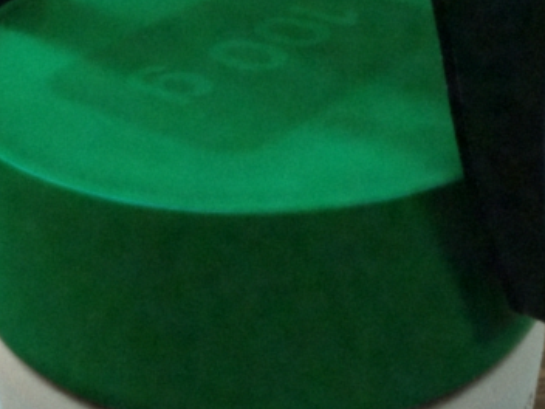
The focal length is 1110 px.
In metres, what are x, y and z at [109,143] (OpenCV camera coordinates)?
(-0.015, -0.006, 0.102)

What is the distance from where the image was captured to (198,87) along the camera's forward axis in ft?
0.366

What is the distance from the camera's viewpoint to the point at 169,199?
0.303 ft

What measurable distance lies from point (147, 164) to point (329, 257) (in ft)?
0.060

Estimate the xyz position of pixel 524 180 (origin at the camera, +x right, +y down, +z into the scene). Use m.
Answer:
(0.019, -0.002, 0.088)

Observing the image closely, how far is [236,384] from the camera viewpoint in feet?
0.328

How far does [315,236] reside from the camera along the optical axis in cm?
9.2

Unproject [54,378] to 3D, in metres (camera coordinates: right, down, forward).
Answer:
(-0.021, 0.017, 0.108)

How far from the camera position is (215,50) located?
11.9 centimetres

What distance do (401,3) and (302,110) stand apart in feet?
0.095

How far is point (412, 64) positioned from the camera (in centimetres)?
11.5

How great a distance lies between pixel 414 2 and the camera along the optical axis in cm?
12.9

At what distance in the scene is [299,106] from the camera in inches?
4.24

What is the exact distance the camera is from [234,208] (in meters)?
0.091
